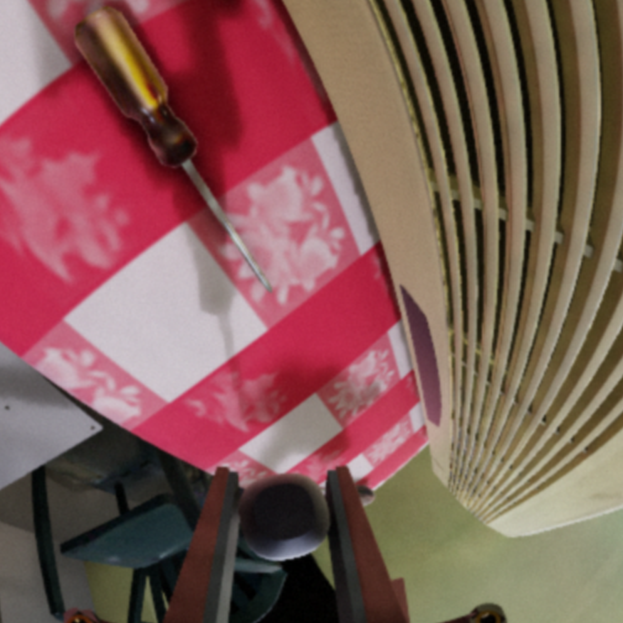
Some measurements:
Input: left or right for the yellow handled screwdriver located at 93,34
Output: left
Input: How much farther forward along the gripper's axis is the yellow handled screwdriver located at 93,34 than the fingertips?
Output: 0.023m
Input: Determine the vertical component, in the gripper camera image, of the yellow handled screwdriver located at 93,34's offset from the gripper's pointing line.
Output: up by 0.169m
